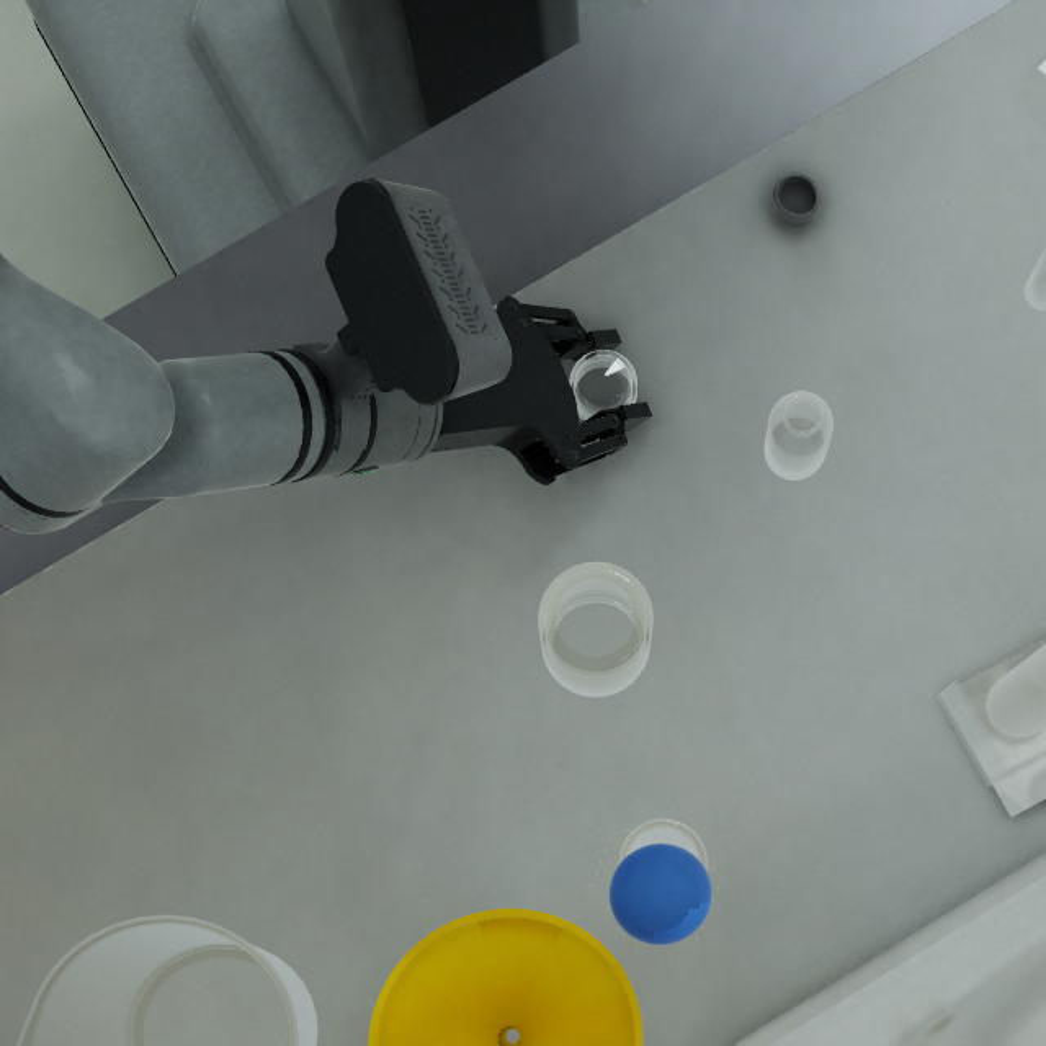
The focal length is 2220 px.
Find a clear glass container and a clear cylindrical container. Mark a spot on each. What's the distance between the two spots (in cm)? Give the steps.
Clear glass container: pixel (803, 435), depth ≈ 105.2 cm
Clear cylindrical container: pixel (603, 625), depth ≈ 102.2 cm
Difference across the image ≈ 13.0 cm
Depth difference = 105.2 - 102.2 = 3.0 cm
Distance = sqrt(difference across the image^2 + depth difference^2) = sqrt(13.0^2 + 3.0^2) = 13.3 cm
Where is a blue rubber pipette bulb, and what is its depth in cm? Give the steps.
Pixel: (639, 888)
Edges: (610, 894), (712, 894)
Span in the image = 712 - 610 = 102 px
Actual span ≈ 3.4 cm
Distance = focal length * actual span / span in the image = 2220 * 3.4 / 102 = 74.0 cm
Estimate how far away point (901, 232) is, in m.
1.141
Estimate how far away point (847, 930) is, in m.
1.072
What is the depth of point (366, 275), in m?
0.913
